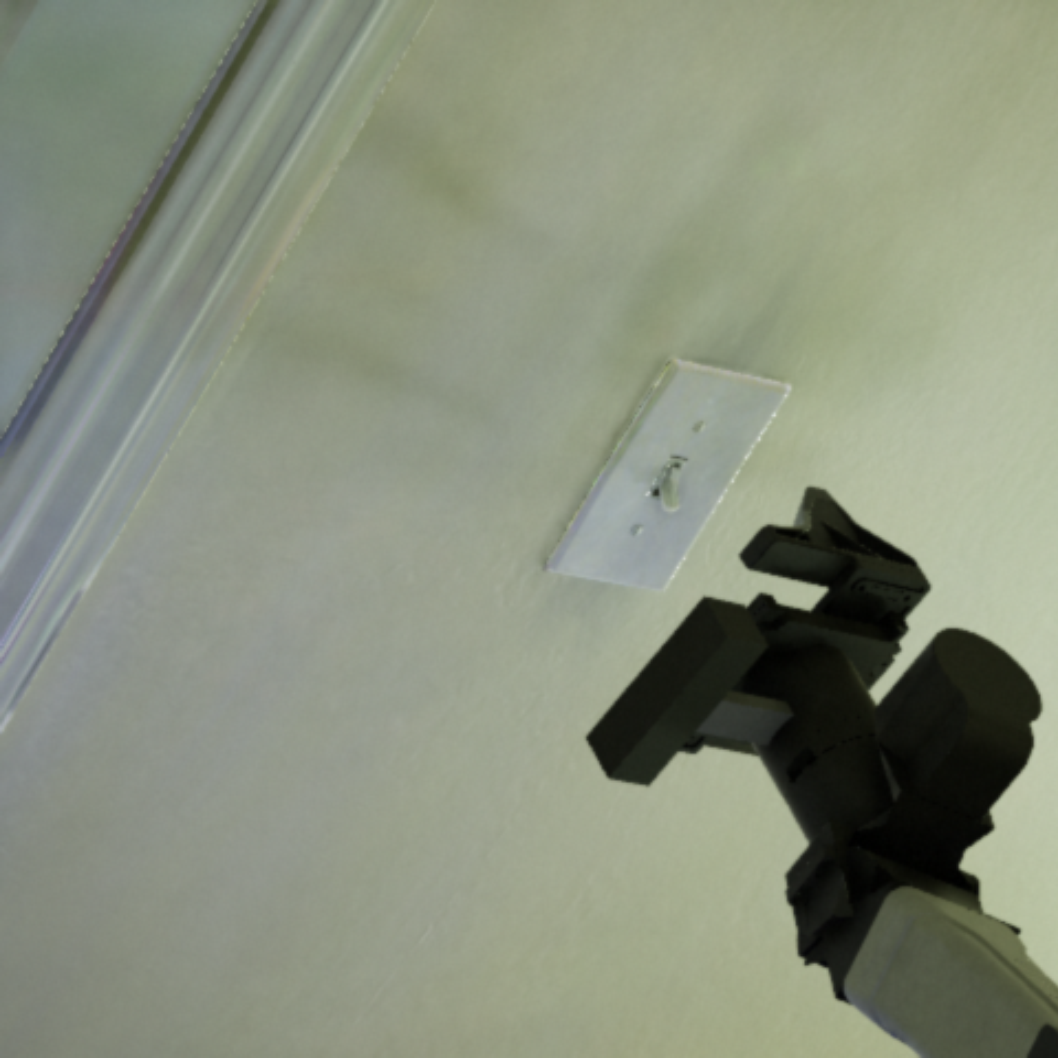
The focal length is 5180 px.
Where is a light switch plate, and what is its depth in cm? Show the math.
Position in the image: (688, 424)
Opposite edges: (600, 581), (731, 371)
Span in the image = √((731 - 600)² + (581 - 371)²) = 248 px
True span ≈ 12.3 cm
Depth = focal length × true span / span in the image = 5180 × 12.3 / 248 = 256.9 cm
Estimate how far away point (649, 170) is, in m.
2.318
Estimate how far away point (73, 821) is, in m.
2.382
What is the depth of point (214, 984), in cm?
250.7
